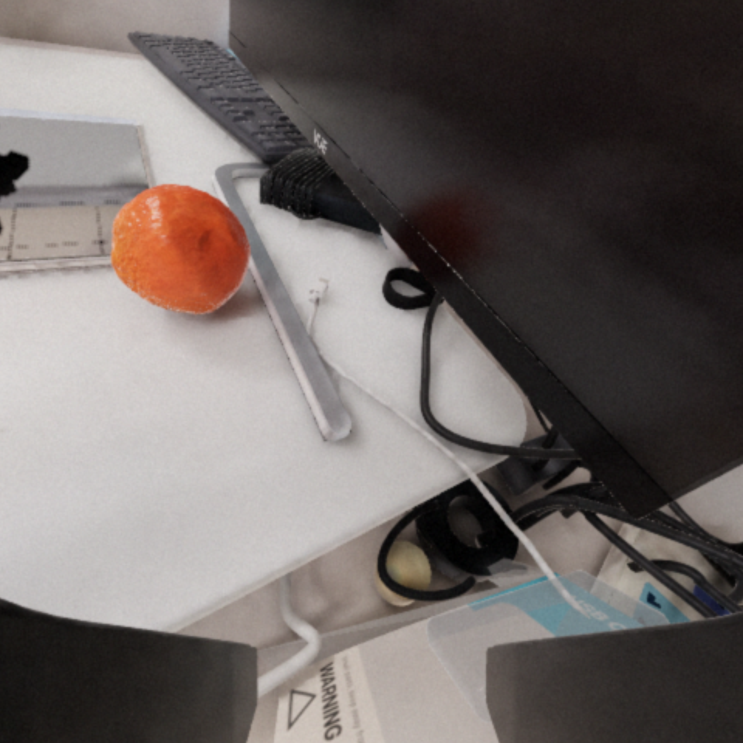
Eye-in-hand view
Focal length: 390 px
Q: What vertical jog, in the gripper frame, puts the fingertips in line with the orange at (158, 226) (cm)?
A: up: 12.0 centimetres
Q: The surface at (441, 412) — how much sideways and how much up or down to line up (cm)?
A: right: 4.8 centimetres, then up: 1.5 centimetres
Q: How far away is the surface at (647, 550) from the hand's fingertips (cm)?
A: about 25.0 centimetres
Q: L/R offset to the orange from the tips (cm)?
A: left: 10.6 centimetres
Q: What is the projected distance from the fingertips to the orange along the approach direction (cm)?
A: about 12.7 centimetres
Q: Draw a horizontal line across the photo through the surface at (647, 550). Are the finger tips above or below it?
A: below
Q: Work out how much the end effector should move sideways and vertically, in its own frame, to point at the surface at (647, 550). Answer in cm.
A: right: 17.7 centimetres, then down: 7.1 centimetres
